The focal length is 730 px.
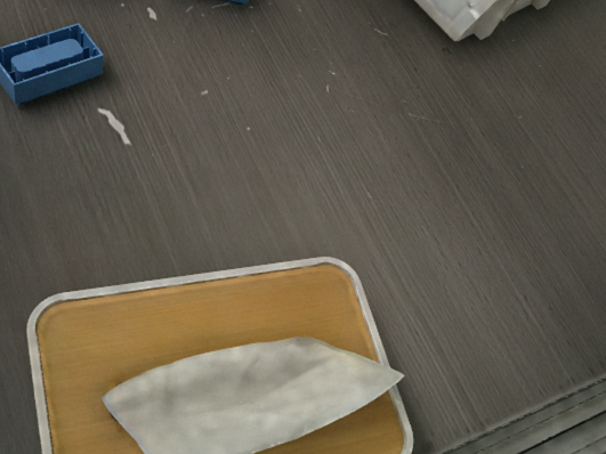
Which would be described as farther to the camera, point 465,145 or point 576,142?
point 576,142

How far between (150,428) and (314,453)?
0.085 meters

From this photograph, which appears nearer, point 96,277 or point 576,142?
point 96,277

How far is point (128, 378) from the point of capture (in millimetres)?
356

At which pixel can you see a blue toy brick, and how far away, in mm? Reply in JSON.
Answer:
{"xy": [21, 63], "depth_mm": 481}

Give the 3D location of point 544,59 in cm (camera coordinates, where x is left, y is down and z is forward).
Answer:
(-22.1, -15.2, 66.4)

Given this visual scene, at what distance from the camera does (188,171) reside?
0.499m

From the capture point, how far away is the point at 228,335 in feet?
1.249

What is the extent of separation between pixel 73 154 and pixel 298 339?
20.9cm

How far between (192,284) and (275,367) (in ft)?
0.215

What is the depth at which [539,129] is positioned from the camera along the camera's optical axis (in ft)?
2.016

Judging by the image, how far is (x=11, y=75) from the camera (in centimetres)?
48.4

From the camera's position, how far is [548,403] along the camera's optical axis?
480 mm

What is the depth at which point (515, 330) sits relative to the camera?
50.3 centimetres

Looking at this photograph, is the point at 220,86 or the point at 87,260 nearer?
the point at 87,260

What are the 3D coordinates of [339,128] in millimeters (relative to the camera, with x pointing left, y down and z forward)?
(-28, -75, 556)

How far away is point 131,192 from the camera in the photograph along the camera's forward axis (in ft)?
1.573

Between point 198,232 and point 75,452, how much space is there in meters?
0.179
